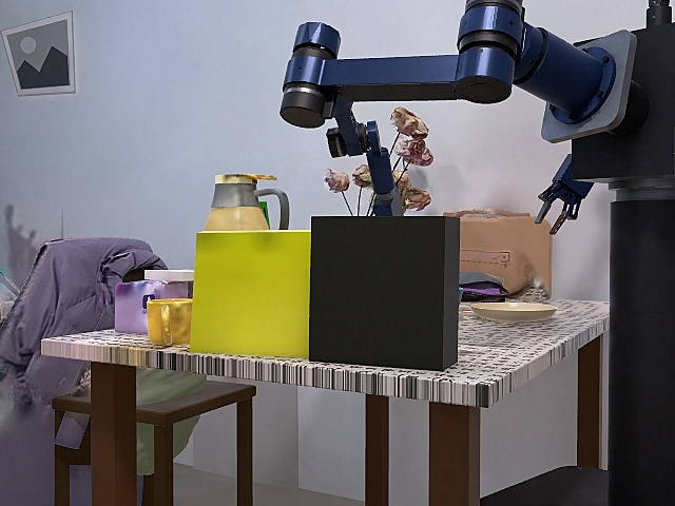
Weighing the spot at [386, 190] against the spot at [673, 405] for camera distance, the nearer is the spot at [673, 405].
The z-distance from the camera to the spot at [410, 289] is 3.5 ft.
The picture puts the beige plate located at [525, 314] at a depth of 5.3 ft.
